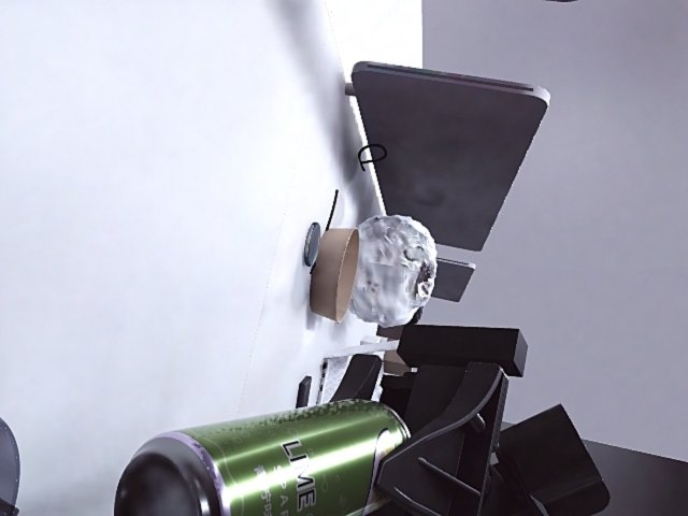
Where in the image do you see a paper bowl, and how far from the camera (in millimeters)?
(344,264), 1181 millimeters

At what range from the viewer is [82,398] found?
402mm

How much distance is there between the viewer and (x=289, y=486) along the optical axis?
21.9cm

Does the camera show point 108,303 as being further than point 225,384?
No

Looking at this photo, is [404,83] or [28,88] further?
[404,83]

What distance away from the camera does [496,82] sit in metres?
0.897

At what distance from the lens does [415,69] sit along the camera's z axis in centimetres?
92.0

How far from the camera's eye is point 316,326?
115.2 cm

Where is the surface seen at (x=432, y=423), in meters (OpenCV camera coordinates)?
(0.048, 0.090, 0.316)

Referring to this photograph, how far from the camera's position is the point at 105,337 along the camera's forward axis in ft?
1.371

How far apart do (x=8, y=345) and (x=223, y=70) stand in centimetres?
31.2

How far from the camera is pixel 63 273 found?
0.359 metres

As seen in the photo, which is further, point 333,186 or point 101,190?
point 333,186

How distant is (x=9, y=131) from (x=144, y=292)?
0.189 metres

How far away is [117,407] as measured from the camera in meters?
0.452

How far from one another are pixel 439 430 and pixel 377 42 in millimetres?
1103

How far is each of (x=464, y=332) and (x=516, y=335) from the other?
38 millimetres

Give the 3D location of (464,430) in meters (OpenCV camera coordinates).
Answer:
(0.071, 0.101, 0.338)
